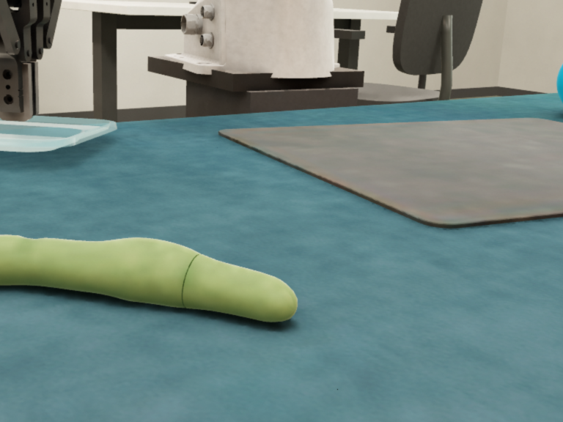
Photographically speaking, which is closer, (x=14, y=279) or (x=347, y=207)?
(x=14, y=279)

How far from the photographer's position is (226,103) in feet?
2.771

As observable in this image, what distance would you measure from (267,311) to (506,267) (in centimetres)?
11.3

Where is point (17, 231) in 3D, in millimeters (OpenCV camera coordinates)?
(-105, 8, 313)

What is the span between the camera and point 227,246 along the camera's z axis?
0.308m

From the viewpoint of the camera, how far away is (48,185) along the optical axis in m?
0.386

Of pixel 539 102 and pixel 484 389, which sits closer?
pixel 484 389

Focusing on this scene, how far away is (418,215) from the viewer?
1.170 ft

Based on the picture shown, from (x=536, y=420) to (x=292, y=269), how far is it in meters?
0.114

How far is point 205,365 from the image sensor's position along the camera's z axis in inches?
8.23

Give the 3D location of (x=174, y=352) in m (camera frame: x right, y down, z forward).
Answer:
(-0.029, 0.039, 0.216)

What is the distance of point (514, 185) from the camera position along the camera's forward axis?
1.389ft

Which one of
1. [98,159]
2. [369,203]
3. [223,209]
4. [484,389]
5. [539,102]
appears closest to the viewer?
[484,389]

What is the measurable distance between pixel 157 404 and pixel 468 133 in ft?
1.444

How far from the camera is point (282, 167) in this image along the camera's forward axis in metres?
0.453

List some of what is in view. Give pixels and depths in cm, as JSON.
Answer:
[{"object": "gray mat", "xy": [462, 189], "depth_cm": 40.9}]

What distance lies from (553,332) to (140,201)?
0.196m

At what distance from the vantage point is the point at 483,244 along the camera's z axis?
1.074 ft
